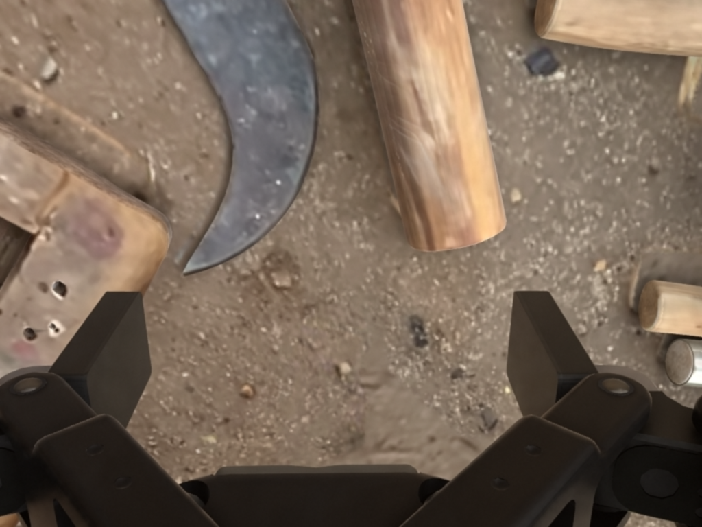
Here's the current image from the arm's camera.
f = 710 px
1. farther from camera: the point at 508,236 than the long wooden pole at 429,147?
Yes.
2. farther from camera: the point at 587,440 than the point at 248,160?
No.
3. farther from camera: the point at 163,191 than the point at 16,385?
Yes.
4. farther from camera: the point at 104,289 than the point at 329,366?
No.
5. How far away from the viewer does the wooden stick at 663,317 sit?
Approximately 49.4 centimetres.
